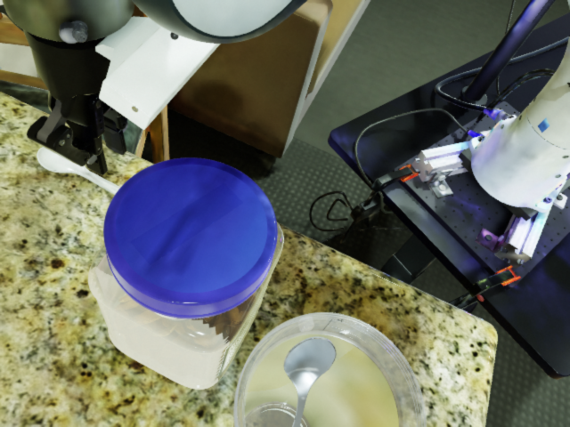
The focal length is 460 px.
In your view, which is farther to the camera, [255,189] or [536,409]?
[536,409]

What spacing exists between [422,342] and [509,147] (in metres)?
0.453

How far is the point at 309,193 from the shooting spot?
5.825ft

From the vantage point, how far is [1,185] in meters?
0.480

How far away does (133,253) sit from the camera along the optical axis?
28.2 centimetres

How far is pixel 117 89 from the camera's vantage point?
0.976 feet

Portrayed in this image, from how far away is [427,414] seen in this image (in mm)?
437

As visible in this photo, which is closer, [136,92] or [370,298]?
[136,92]

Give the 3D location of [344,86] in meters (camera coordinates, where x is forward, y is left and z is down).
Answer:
(2.150, -0.278, -0.596)

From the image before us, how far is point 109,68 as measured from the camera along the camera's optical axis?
30.3 cm

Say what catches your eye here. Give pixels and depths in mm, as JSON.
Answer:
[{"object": "metal spoon", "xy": [299, 360], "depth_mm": 311}]

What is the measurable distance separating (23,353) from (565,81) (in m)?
0.753

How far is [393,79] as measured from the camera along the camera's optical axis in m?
2.248

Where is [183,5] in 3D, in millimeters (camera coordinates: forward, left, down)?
(219, 49, -100)

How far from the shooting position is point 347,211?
176.5 centimetres

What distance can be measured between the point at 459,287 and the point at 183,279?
157.9cm

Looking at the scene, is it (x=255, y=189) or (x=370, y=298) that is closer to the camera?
(x=255, y=189)

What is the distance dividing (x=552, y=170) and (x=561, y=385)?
1.137 meters
